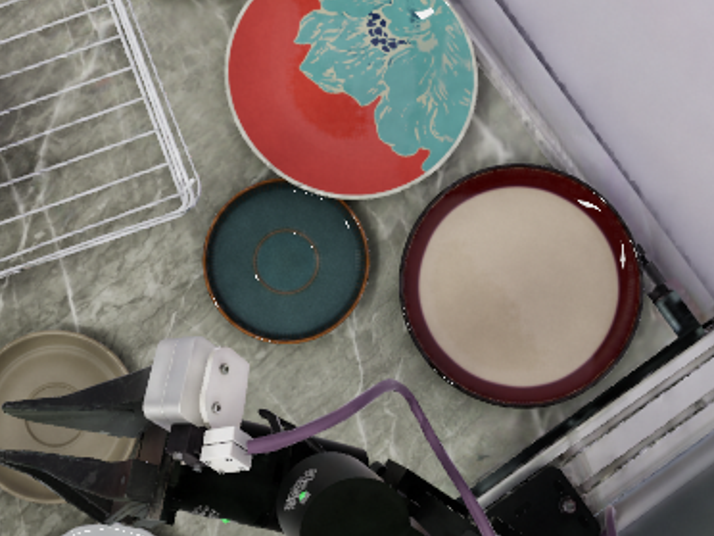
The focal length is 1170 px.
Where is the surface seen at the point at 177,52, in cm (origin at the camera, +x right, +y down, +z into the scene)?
(-15.7, -18.8, 101.9)

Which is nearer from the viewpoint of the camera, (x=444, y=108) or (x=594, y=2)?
(x=594, y=2)

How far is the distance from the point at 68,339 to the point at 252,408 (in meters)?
0.166

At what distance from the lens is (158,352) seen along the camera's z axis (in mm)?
570

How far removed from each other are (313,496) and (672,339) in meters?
0.529

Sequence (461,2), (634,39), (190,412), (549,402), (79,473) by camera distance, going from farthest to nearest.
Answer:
1. (461,2)
2. (549,402)
3. (634,39)
4. (79,473)
5. (190,412)

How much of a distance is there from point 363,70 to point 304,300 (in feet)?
0.677

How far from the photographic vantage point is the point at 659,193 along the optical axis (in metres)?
1.023

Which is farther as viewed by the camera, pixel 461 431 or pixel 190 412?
pixel 461 431

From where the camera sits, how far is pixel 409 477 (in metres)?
0.674

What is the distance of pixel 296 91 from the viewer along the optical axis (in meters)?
1.011

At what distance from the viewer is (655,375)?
1.012m

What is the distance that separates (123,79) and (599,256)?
1.442 ft

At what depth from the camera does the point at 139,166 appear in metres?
1.008

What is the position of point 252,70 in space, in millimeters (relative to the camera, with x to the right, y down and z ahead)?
(-90, -170, 1005)

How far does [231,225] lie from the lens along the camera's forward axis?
39.39 inches

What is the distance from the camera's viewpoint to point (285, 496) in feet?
2.025
